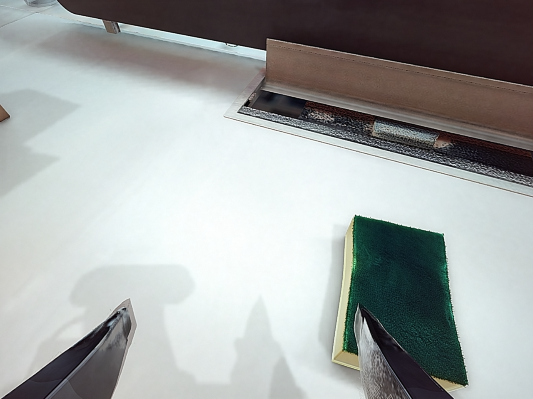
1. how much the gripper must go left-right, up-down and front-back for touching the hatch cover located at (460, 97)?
Right by 9.5 in / up by 2.4 in / forward by 11.1 in.
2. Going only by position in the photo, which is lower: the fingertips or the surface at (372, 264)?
The fingertips.
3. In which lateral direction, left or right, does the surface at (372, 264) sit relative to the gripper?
Right.
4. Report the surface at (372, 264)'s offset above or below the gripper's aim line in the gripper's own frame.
Down by 1.5 in.
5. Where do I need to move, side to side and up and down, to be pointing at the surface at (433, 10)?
Right by 7.7 in / up by 6.0 in.
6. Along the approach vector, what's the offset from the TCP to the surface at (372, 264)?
3.4 in.
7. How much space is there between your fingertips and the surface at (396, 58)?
15.4 in.
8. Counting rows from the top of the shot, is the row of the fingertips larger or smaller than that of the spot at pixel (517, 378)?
Smaller.
